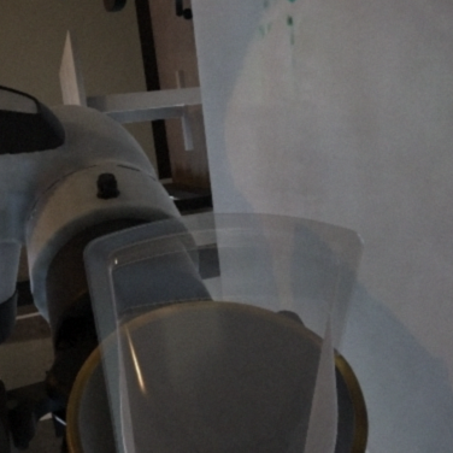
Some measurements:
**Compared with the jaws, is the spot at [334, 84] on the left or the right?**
Right.

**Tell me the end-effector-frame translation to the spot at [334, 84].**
You'd move 7.0 cm right, 1.9 cm down and 28.6 cm forward.

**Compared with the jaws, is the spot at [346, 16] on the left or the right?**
Right.

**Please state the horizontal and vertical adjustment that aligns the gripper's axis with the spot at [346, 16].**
The in-plane displacement from the gripper axis to the spot at [346, 16] amounts to 7.2 cm right and 2.4 cm up.

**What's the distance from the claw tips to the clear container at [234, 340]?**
The gap is 1.9 cm.

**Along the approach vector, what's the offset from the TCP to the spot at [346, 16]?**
Approx. 28.2 cm.

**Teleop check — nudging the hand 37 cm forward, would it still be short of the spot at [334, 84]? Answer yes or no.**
No

